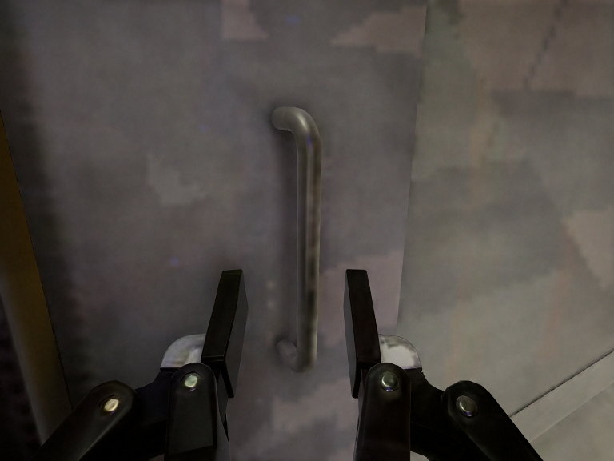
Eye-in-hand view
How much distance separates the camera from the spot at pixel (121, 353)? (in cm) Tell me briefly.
Looks like 14.6cm.
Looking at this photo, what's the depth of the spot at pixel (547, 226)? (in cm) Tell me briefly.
28.6cm.
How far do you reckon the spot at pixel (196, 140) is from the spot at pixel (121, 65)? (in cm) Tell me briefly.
About 3.2cm.
